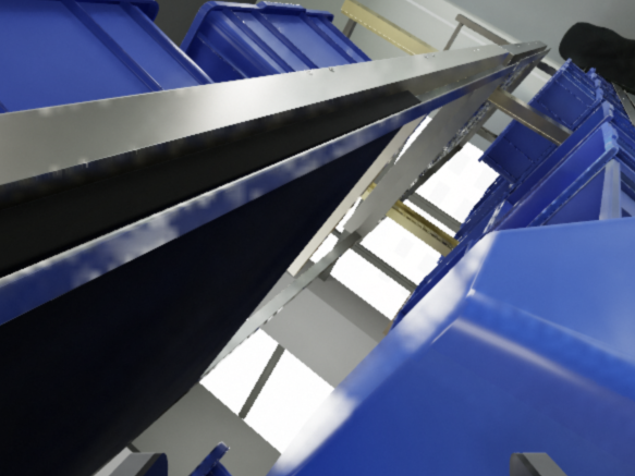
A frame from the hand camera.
What distance separates the spot at pixel (257,70) from the camera?
Answer:
~65.4 centimetres
Ranking the spot at pixel (77,228) and the spot at pixel (124,125) by distance from the camera, which comes out farther?
Answer:
the spot at pixel (124,125)
What distance separates the spot at pixel (170,44) from the camera?
Answer:
~52.5 centimetres
Can you tell me which is farther away, the spot at pixel (277,303) or the spot at pixel (535,399)?
Answer:
the spot at pixel (277,303)
Let me know whether the spot at pixel (588,459) is farther from the camera than 30 centimetres.
Answer:
no
